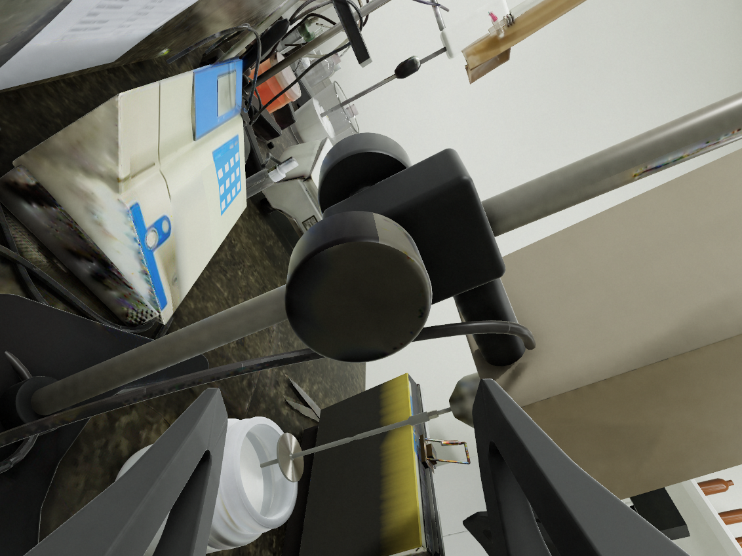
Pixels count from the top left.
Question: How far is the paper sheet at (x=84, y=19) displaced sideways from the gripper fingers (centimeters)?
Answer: 18.1 left

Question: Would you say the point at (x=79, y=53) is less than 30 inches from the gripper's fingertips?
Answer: Yes

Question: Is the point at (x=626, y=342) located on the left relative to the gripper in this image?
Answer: No

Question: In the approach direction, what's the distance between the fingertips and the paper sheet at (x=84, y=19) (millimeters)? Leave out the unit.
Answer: 275

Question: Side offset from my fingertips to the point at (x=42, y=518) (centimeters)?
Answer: 18.8 left

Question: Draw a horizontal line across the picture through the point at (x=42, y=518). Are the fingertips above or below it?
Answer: Above

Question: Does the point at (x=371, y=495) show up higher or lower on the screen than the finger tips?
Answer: Lower

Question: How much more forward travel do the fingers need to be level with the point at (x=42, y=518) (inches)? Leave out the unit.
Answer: 1.8

